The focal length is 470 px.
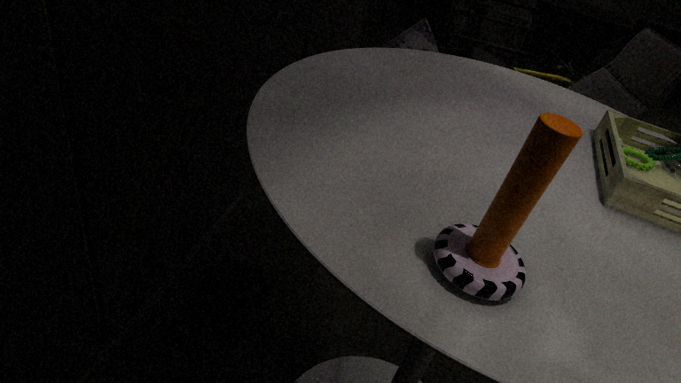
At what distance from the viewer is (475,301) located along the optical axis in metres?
0.49

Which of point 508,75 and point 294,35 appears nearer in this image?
point 508,75

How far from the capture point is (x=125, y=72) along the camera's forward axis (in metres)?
1.11

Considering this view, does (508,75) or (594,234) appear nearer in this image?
(594,234)

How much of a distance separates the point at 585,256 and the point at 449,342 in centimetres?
26.6

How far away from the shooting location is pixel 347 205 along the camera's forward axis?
0.57 metres

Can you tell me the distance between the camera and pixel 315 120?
72.7cm

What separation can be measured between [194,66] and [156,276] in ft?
2.45

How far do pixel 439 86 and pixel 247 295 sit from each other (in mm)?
1142

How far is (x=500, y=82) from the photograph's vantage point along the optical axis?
1.05 metres

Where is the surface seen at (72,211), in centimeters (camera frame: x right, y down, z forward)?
(-63.0, 4.7, 109.5)

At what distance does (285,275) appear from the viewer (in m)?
1.87

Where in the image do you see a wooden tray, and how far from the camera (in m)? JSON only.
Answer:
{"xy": [616, 178], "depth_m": 0.698}

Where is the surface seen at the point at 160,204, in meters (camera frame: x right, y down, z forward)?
(-0.576, 0.041, 1.497)

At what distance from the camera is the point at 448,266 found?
488 mm

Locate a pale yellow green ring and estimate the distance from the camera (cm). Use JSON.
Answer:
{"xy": [647, 164], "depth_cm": 81.9}

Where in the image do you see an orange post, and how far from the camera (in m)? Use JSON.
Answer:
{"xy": [488, 267], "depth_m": 0.496}

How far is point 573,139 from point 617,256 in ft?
0.95

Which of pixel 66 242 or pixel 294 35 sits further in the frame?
pixel 294 35

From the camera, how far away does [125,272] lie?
1431mm
